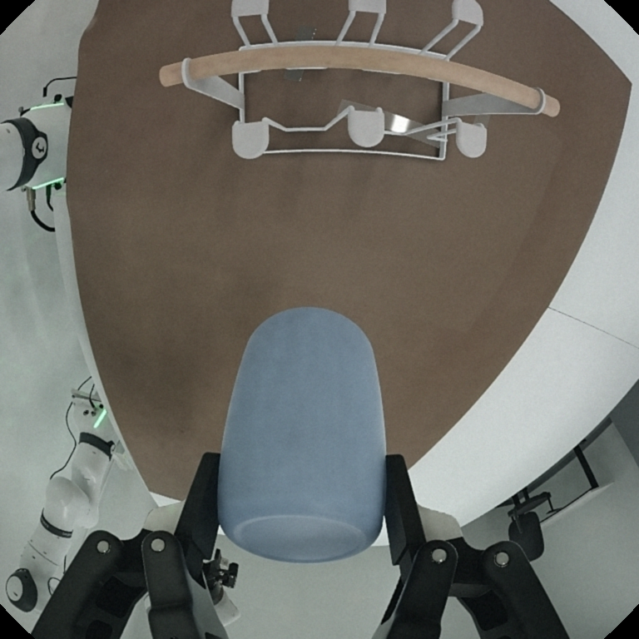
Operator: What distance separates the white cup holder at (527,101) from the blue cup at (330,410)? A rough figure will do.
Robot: Looks like 0.21 meters.
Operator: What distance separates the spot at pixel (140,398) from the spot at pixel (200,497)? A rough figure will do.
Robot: Looks like 0.61 meters.
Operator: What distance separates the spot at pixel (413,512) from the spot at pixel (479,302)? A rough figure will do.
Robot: Looks like 0.41 meters.
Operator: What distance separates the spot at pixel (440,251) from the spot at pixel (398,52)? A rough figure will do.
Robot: Looks like 0.28 meters.
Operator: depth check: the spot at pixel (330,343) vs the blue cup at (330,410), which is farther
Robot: The spot at pixel (330,343) is farther.
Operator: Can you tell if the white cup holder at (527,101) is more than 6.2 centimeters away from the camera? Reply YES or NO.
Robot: YES
